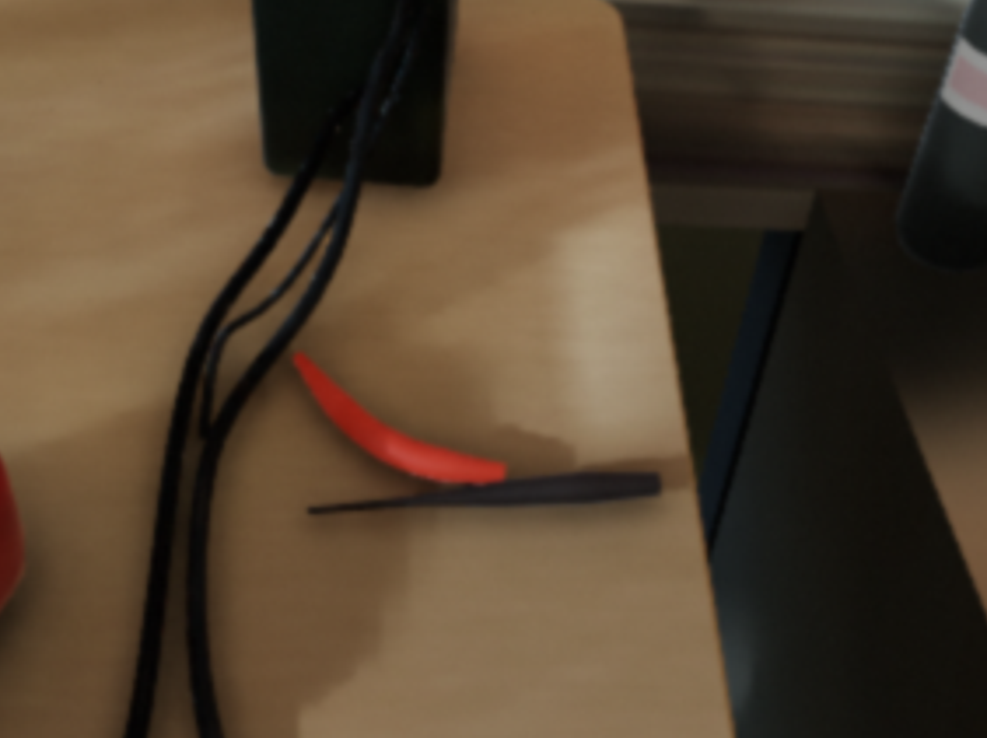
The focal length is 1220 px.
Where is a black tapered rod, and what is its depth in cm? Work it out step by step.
Location: (628, 487)
Edges: (329, 504), (661, 482)
Span in the image = sqrt((661 - 329)^2 + (504 - 482)^2) = 333 px
Physical span ≈ 10.2 cm
Distance from the camera = focal length * physical span / span in the image = 1220 * 10.2 / 333 = 37.4 cm
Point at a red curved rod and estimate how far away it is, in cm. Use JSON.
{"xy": [379, 438], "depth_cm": 38.2}
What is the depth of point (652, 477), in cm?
38.3
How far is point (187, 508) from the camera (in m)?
0.365
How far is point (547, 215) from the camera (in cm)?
50.0
